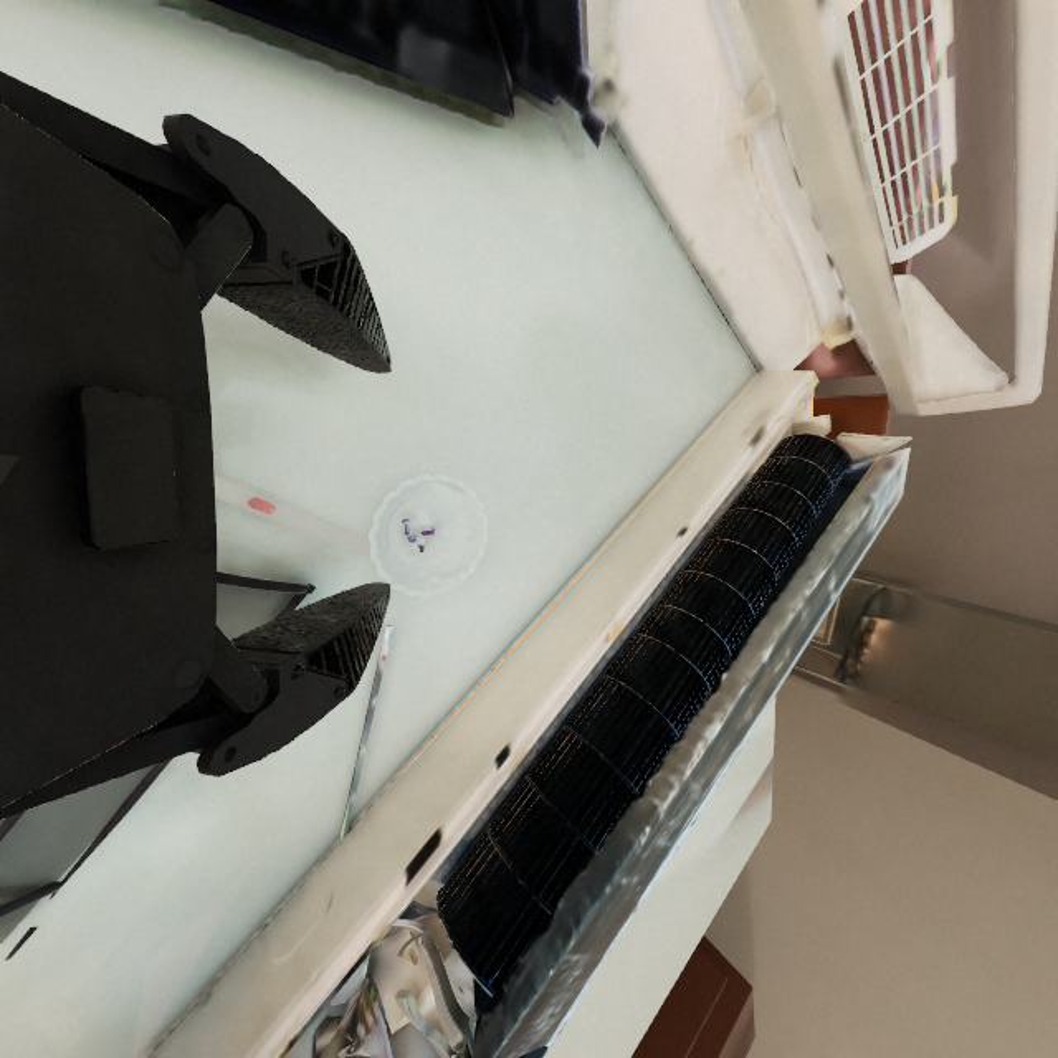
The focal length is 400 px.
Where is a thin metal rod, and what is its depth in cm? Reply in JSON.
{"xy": [377, 675], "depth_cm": 28.5}
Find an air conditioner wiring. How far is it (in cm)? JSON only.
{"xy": [356, 1027], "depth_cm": 25.9}
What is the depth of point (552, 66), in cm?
24.7
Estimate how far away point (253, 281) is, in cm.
10.5
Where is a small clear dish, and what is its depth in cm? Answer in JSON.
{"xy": [448, 554], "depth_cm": 30.2}
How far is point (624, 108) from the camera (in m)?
0.31
